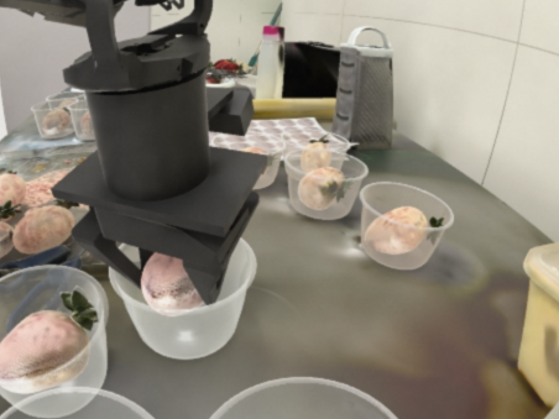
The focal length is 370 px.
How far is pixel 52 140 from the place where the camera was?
618 mm

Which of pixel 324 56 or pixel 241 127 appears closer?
pixel 241 127

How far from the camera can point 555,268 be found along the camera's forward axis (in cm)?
21.0

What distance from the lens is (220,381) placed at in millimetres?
226

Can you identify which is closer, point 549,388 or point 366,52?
point 549,388

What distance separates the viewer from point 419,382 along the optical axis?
0.236 m

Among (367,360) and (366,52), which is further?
(366,52)

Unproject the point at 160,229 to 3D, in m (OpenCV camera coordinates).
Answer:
(-0.057, 0.009, 0.174)

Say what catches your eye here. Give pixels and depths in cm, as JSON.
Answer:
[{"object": "filled clear cup", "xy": [401, 251], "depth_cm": 33.8}]

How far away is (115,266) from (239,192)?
0.319 feet

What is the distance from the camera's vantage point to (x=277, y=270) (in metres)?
0.340

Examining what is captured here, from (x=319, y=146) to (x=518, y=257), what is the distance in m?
0.308

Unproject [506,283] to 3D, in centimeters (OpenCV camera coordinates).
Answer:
(24.9, 7.6, 35.1)

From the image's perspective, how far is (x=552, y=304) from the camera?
0.201m

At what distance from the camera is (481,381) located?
0.778ft

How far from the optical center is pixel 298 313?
29.2cm

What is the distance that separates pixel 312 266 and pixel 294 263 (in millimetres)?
17

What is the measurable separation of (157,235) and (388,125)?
59.7 cm
